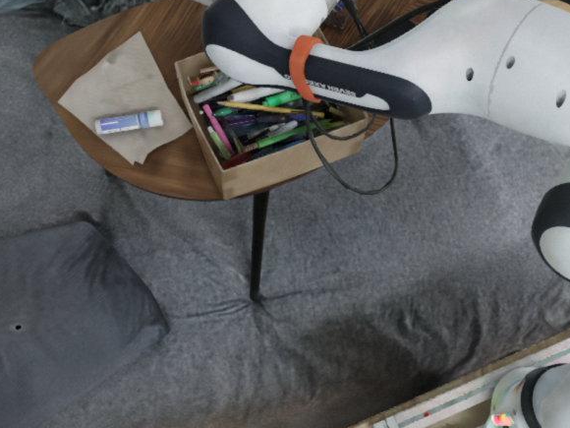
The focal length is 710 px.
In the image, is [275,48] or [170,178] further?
[170,178]

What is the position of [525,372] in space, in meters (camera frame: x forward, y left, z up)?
(1.111, -0.384, -0.253)

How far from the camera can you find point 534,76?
1.896 feet

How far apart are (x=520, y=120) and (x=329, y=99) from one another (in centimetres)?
18.7

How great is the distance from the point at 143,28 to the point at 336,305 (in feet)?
2.274

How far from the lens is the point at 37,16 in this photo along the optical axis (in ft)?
5.642

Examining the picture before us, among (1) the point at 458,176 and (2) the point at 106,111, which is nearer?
(2) the point at 106,111

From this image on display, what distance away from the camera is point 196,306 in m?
1.526

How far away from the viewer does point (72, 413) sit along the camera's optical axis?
1.472m

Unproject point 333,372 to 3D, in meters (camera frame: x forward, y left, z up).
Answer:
(1.532, -0.106, -0.344)

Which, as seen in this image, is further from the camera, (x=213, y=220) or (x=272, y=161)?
(x=213, y=220)

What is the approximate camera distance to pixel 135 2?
66.73 inches

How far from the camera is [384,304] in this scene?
1.547 metres

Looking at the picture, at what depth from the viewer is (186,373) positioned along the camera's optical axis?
1.497m

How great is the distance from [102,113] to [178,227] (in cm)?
46.5

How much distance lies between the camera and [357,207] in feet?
5.264

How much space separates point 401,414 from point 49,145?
3.267ft
